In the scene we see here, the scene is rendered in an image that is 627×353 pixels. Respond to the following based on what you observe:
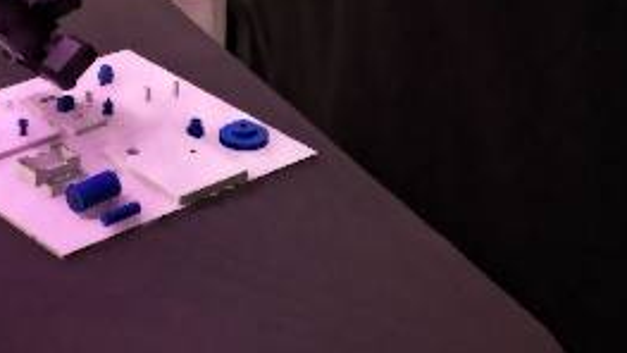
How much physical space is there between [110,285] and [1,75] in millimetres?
536

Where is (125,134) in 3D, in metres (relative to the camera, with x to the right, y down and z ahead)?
(-0.234, -0.052, 1.998)

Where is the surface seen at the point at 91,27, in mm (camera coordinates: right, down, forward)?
(-317, -213, 2292)

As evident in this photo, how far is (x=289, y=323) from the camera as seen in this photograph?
166.7cm

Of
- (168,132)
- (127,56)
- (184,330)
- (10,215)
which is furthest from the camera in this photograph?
(127,56)

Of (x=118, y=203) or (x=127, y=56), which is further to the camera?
(x=127, y=56)

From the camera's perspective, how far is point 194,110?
2.06 m

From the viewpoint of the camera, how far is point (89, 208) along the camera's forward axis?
1823 millimetres

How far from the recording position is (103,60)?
2183mm

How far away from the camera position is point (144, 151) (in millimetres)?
1934

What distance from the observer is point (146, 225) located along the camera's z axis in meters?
1.82

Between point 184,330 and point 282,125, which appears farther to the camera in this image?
point 282,125

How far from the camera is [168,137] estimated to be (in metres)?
1.97

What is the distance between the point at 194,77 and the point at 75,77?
0.30 m

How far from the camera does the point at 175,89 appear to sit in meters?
2.09

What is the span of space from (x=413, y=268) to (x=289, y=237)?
146mm

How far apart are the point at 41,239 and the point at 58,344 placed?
0.637 ft

